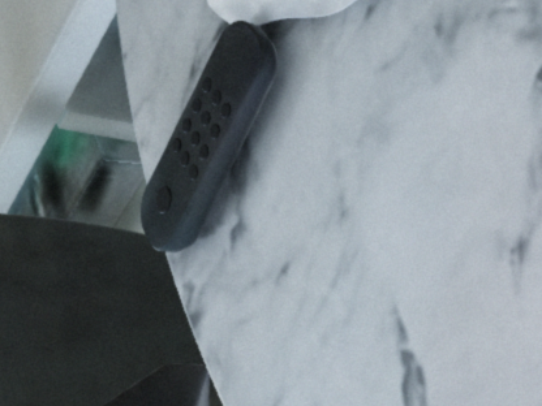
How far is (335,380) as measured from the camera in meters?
0.44

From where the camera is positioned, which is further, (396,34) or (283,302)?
(283,302)

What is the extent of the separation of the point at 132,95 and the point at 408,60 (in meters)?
0.21

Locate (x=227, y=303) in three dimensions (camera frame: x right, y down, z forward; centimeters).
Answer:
(-1.9, 4.3, 50.1)

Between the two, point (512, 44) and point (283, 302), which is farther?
point (283, 302)

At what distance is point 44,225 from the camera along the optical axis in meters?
0.99

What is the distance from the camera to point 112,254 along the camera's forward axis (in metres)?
1.01

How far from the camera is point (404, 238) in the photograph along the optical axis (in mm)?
413

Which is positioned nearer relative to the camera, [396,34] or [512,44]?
[512,44]

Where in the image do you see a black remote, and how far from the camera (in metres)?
[205, 165], 0.498 metres

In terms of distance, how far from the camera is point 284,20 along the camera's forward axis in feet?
1.61

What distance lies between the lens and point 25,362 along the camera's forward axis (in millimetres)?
858

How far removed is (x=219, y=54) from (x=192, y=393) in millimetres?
412

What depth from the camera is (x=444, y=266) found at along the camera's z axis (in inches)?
15.54

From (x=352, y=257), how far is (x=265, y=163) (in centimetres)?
7.3

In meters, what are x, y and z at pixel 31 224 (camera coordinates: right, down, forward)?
(-0.198, 0.018, 0.986)

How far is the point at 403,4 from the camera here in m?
0.43

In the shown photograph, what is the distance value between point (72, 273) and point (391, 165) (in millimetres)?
571
